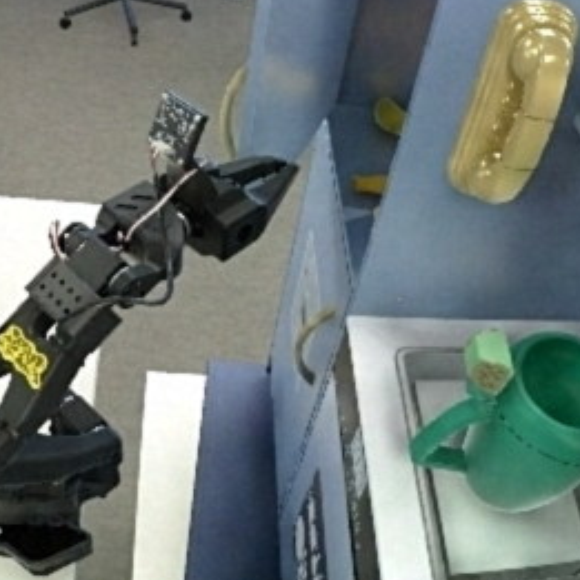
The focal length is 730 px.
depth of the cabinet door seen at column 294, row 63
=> 53.2 centimetres.
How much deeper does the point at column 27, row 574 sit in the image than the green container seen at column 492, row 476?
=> 8.5 centimetres.
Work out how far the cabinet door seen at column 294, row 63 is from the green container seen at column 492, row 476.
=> 33.3 centimetres.
